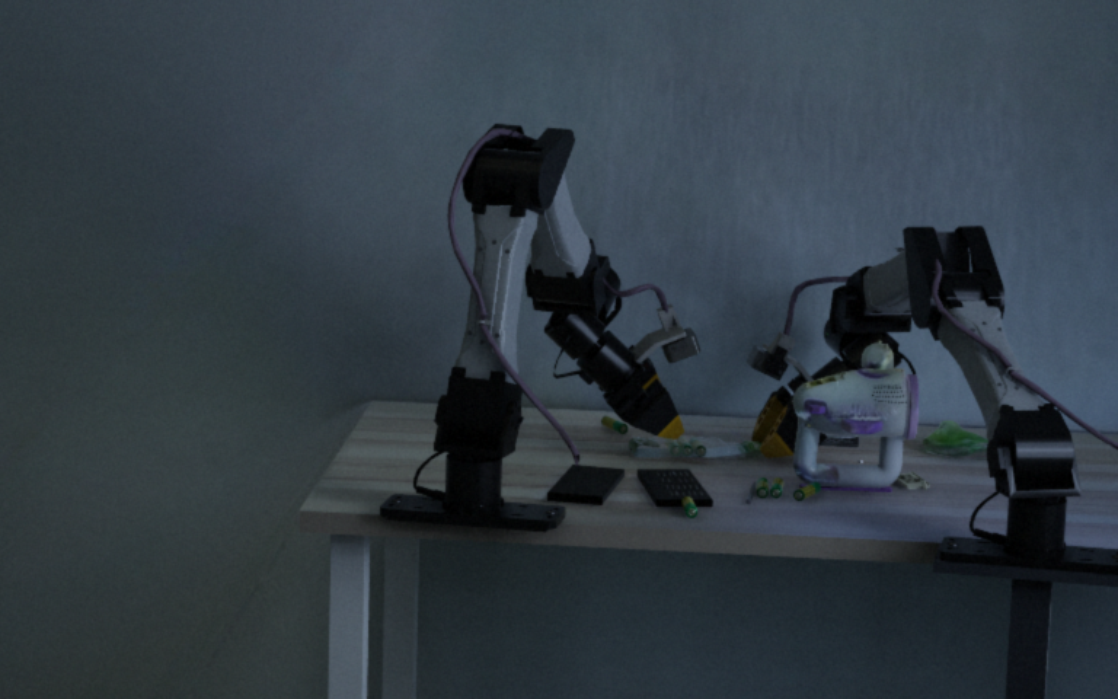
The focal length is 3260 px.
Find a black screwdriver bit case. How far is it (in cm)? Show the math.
Position in the image: (679, 482)
Edge pixels: (643, 487), (703, 487)
Apparent size = 703 - 643 = 60 px
True size ≈ 6.9 cm
Depth = focal length × true size / apparent size = 3260 × 6.9 / 60 = 374.9 cm
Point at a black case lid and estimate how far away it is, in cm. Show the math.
Position in the image: (593, 481)
Edge pixels: (556, 482), (615, 487)
Apparent size = √((615 - 556)² + (487 - 482)²) = 59 px
True size ≈ 6.9 cm
Depth = focal length × true size / apparent size = 3260 × 6.9 / 59 = 381.3 cm
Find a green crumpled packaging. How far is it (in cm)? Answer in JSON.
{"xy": [948, 434], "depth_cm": 401.0}
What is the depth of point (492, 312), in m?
3.605
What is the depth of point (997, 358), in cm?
358.0
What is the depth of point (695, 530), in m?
3.604
